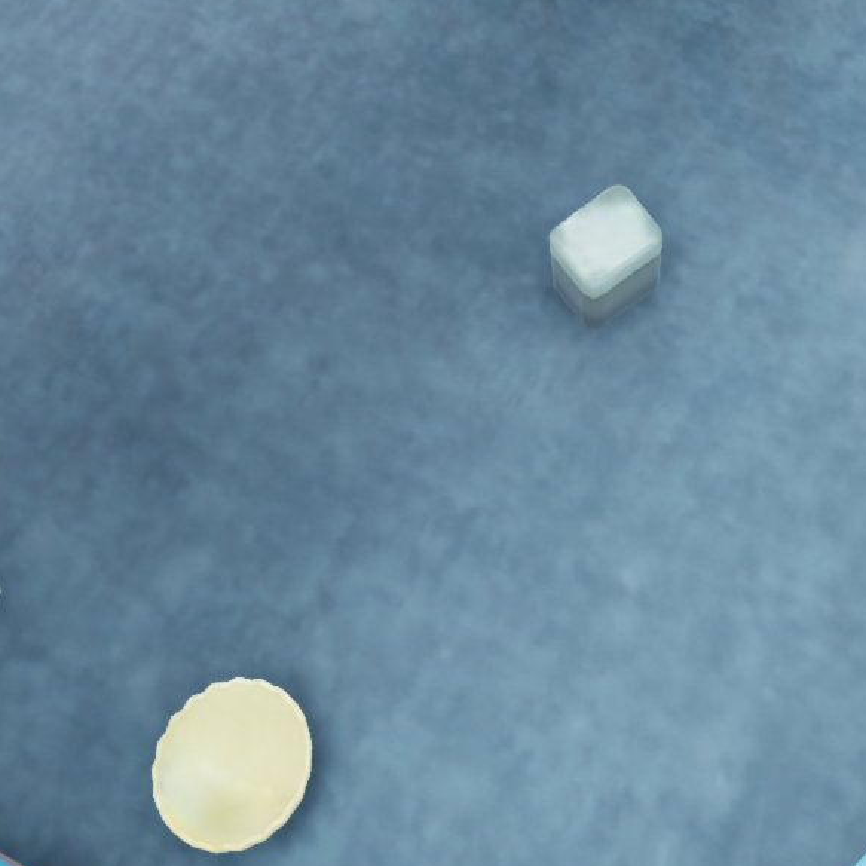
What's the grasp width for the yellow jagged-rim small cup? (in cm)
5.0 cm

